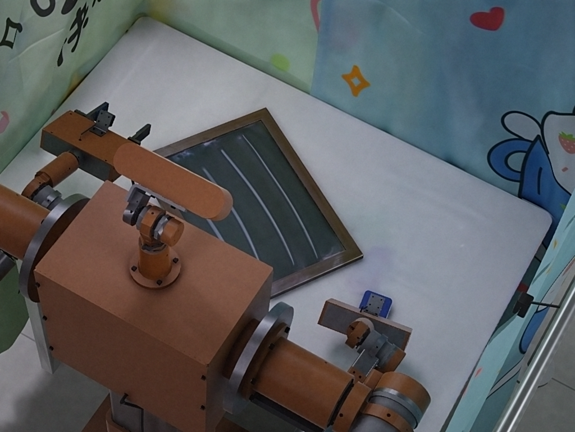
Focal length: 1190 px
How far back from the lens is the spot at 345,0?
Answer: Estimated at 229 cm.
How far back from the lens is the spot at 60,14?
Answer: Estimated at 216 cm.
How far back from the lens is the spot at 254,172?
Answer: Estimated at 241 cm.
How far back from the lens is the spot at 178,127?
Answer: Estimated at 247 cm.
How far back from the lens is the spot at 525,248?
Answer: Estimated at 237 cm.
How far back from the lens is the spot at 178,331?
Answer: Estimated at 154 cm.
